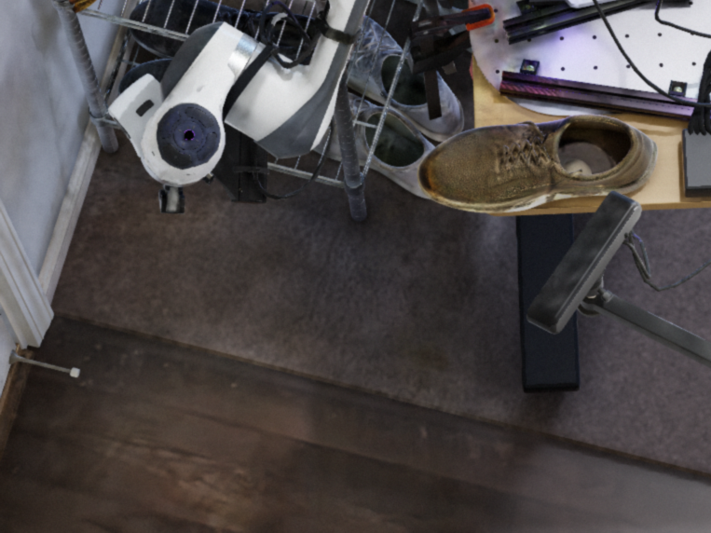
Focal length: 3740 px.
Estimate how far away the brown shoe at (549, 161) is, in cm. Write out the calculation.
Real size ≈ 29.4 cm
Endpoints: (417, 179), (657, 148)
Apparent size = √((657 − 417)² + (179 − 148)²) = 242 px
Distance from the camera = focal length × real size ÷ apparent size = 3740 × 29.4 ÷ 242 = 454.4 cm
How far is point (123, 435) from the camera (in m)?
5.317
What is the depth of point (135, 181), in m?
5.439
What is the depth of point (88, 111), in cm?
531.5
